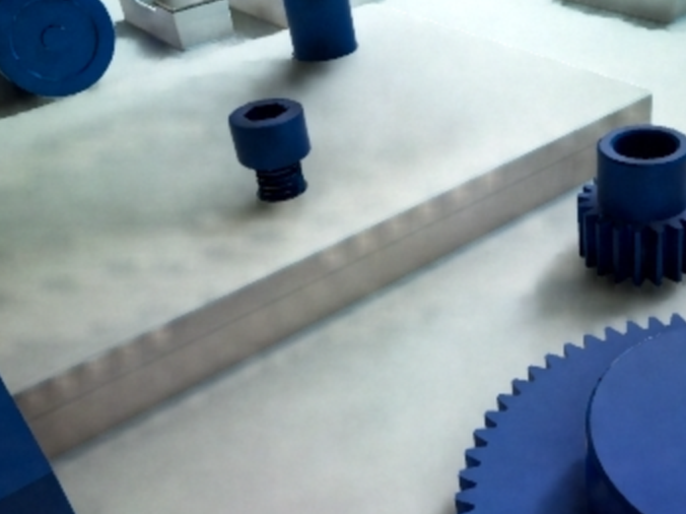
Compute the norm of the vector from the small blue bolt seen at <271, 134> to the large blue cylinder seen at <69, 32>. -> 0.132 m
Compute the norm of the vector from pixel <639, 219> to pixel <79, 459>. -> 0.090 m
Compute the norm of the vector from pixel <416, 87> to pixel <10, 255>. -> 0.087 m
